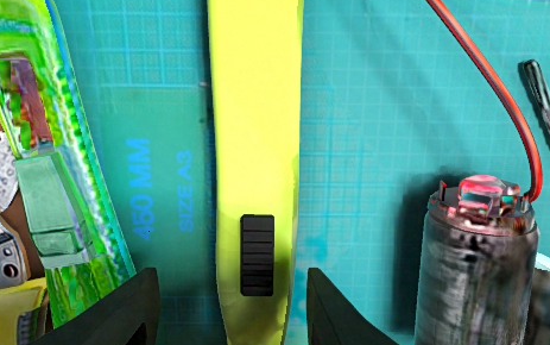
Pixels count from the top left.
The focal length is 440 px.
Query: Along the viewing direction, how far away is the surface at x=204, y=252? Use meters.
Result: 0.143 meters
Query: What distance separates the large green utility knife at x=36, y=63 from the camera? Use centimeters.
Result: 11.3 centimeters
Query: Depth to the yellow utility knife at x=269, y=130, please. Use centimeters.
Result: 12.0 centimeters
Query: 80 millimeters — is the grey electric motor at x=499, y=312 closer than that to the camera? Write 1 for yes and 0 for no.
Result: 0
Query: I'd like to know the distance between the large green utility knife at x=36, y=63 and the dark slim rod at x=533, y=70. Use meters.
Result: 0.137 meters
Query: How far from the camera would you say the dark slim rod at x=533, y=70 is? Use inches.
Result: 4.9 inches
